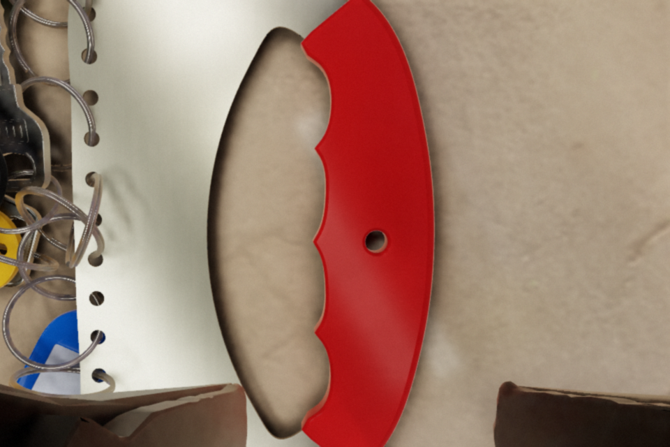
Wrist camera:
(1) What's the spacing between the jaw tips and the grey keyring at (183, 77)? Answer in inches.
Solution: Distance is 3.3 inches.
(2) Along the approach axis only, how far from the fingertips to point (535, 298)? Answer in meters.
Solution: Around 0.047 meters forward.
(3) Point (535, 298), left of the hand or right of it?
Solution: Right.
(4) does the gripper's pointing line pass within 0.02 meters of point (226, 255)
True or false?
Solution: False
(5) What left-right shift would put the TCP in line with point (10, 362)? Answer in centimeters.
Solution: 9.0 centimeters left, more or less.
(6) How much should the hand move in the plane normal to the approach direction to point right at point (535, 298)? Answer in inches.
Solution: Move 1.9 inches right and 0.7 inches down.
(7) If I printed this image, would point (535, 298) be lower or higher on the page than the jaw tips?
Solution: In the image, point (535, 298) appears higher than the jaw tips.
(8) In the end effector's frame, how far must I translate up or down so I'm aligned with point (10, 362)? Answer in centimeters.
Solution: Move 3.6 centimeters down.
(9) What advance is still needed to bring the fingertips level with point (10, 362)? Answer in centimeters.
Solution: That'd be 4.3 centimeters.
